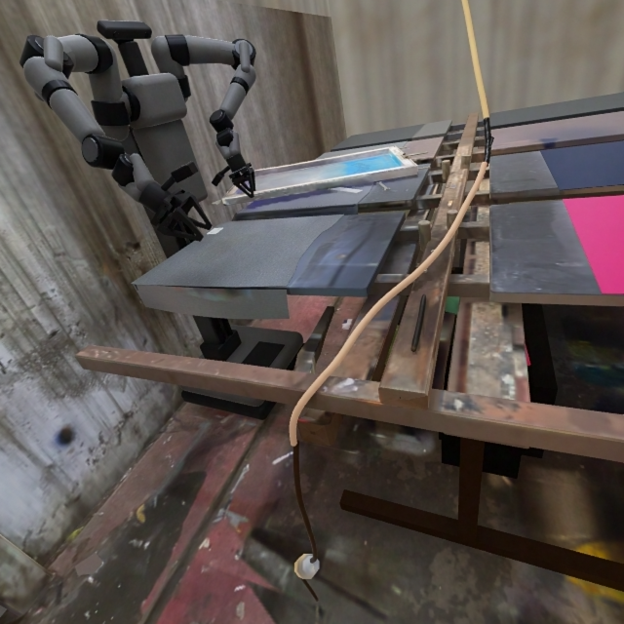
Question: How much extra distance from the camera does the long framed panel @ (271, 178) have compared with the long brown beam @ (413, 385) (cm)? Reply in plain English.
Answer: 114.8 centimetres behind.

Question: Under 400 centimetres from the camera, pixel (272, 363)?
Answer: Yes

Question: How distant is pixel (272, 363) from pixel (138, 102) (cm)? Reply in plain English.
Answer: The distance is about 109.1 centimetres.

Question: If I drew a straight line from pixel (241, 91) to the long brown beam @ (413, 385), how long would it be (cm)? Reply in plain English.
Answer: It's about 123.9 centimetres.

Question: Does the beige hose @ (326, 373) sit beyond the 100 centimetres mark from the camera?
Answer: No

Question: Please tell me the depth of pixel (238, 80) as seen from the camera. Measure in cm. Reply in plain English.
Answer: Roughly 124.4 centimetres.

